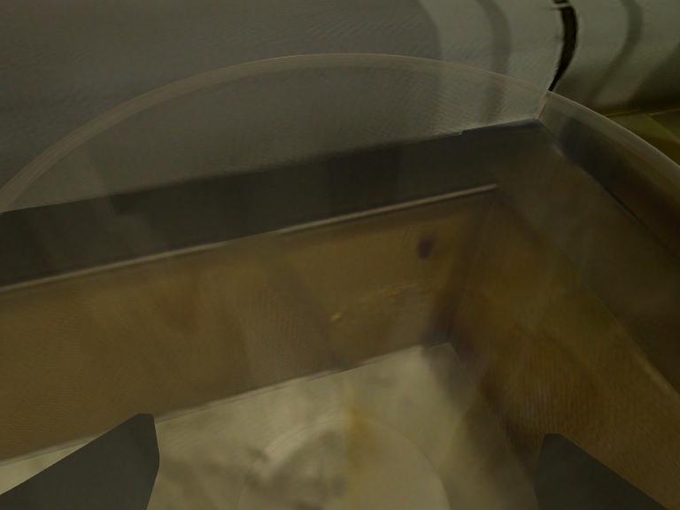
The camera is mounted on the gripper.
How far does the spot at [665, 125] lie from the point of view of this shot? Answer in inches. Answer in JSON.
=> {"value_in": 10.0}
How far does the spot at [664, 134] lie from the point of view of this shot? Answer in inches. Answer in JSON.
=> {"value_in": 9.5}
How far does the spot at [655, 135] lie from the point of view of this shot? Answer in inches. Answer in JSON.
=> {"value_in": 9.5}
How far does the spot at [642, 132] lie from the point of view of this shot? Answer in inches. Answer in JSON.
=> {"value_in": 9.5}
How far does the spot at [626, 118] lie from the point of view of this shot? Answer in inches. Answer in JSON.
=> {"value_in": 9.9}
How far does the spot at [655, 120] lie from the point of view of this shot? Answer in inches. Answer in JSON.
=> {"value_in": 9.8}
